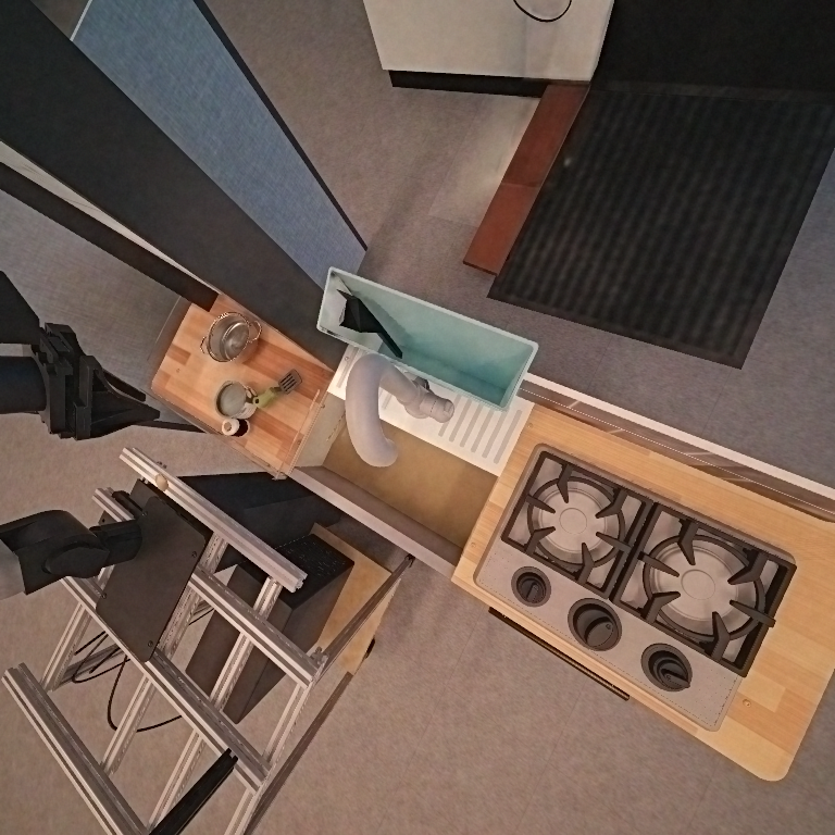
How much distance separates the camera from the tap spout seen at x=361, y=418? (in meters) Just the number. 0.22
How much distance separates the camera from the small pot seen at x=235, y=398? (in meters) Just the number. 0.52
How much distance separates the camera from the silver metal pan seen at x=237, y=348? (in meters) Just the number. 0.57
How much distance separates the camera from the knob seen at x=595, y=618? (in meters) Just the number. 0.34
